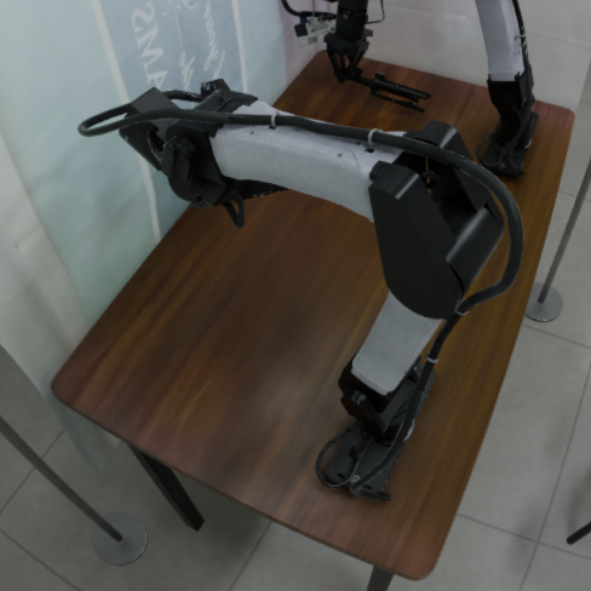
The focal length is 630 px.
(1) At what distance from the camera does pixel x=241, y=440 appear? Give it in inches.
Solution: 32.1 in
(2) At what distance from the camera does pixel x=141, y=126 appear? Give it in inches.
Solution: 24.8 in
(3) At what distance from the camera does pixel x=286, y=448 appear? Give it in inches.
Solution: 31.8 in
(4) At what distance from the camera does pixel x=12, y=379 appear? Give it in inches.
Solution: 67.7 in
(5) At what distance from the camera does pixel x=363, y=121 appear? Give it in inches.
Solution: 46.7 in
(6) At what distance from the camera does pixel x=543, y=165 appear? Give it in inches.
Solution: 42.9 in
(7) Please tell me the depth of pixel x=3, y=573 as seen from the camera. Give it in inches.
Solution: 54.5 in
